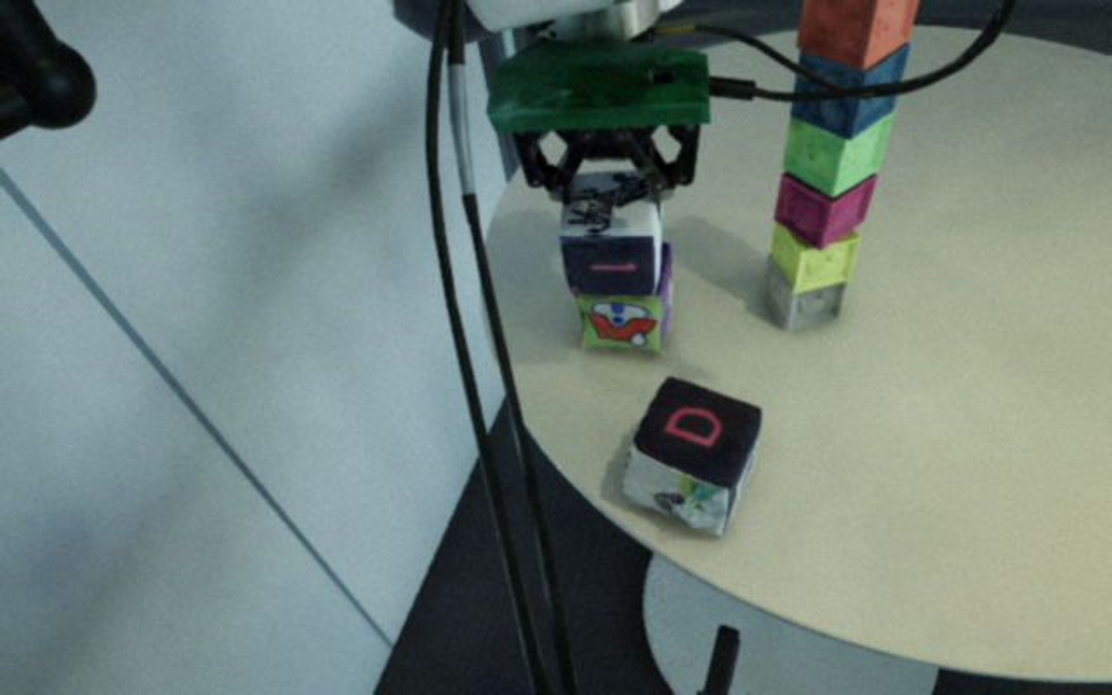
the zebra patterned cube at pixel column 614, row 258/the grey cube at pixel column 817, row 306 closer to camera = zebra patterned cube
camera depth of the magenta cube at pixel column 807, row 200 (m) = 0.611
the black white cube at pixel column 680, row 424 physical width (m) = 0.096
